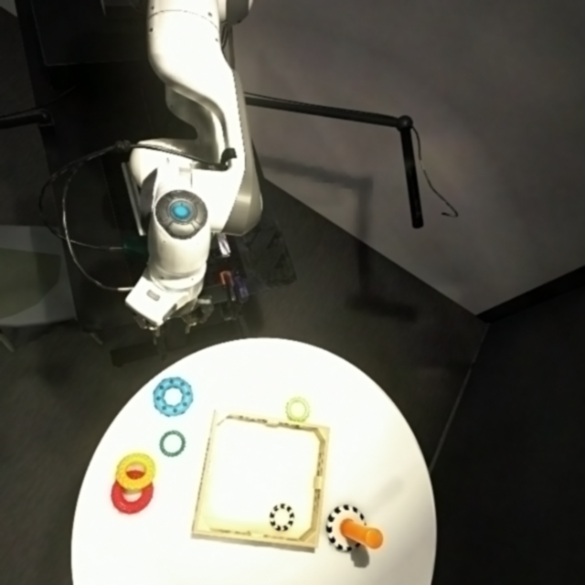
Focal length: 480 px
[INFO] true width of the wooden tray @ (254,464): 11.8 inches
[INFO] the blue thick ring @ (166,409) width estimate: 3.7 inches
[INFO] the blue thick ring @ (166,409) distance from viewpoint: 46.4 inches
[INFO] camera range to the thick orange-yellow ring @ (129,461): 44.2 inches
